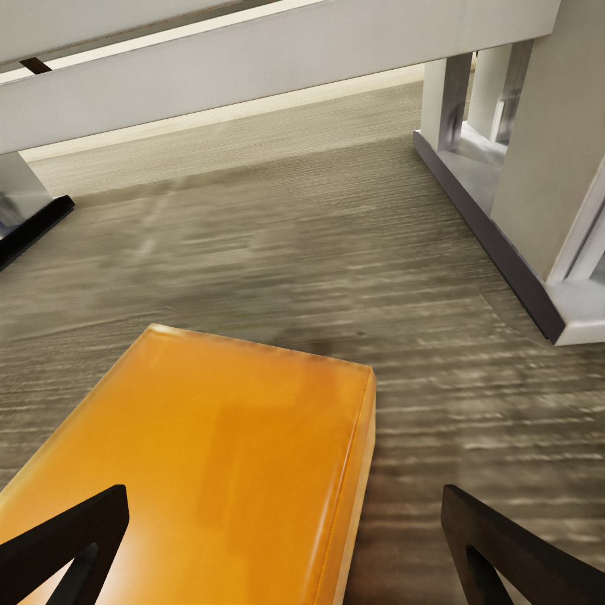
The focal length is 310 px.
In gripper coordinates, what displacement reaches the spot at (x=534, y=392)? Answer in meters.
Using the gripper's own axes, the move from the fingertips to the spot at (x=534, y=392) is 0.288 m to the right, 0.100 m down and 0.266 m forward.
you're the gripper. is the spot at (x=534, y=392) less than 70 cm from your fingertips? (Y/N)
Y
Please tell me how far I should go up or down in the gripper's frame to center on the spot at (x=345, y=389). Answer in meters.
The up/down move of the end effector in its own frame that lines it up with the spot at (x=345, y=389) is 0.034 m down.
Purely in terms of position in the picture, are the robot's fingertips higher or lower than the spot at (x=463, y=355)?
The robot's fingertips are lower in the picture.
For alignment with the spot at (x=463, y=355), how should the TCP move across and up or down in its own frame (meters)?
Go 0.230 m to the right and 0.075 m down.
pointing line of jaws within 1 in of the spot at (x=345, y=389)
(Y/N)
N
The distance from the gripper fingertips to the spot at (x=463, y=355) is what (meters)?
The gap is 0.405 m.
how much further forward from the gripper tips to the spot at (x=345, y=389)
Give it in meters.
0.144 m in the pointing direction.
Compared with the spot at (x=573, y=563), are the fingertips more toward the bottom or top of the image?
The fingertips are closer to the top edge than the spot at (x=573, y=563).
